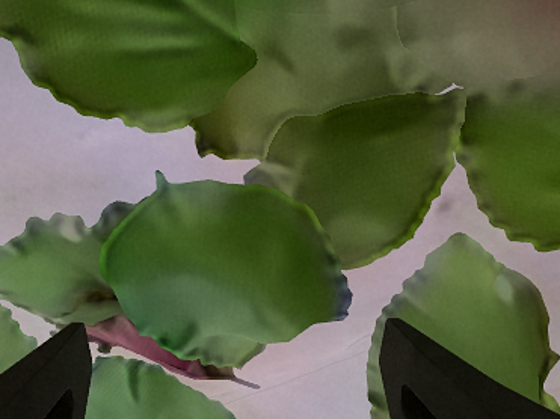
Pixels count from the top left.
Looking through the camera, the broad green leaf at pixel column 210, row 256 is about 12cm away.
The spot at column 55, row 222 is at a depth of 13cm.
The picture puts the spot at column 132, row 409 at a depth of 17cm.
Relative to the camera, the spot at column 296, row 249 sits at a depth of 11cm.
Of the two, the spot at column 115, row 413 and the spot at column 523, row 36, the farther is the spot at column 115, row 413.
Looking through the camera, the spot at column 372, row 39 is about 12cm away.
